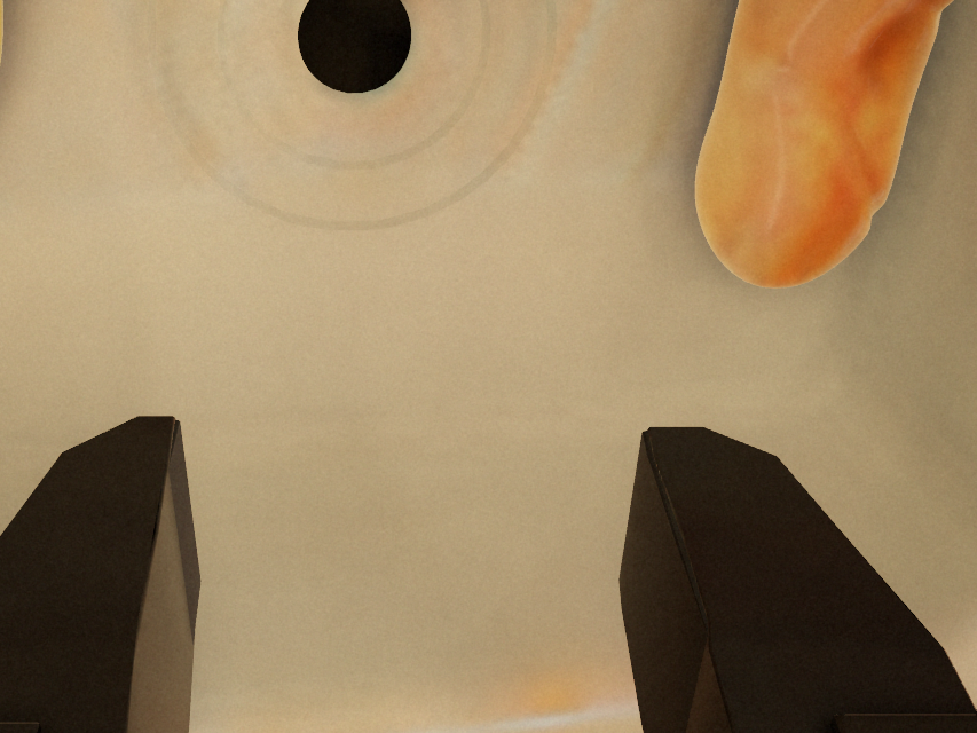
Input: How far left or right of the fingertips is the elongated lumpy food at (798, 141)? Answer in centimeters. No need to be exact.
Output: Close to 6 centimeters right.
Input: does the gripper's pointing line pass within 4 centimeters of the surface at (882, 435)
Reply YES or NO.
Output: NO
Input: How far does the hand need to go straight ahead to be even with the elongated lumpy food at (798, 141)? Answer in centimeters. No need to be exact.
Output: 7 centimeters ahead.
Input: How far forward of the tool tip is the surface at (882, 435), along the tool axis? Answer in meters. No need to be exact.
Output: About 0.08 meters.
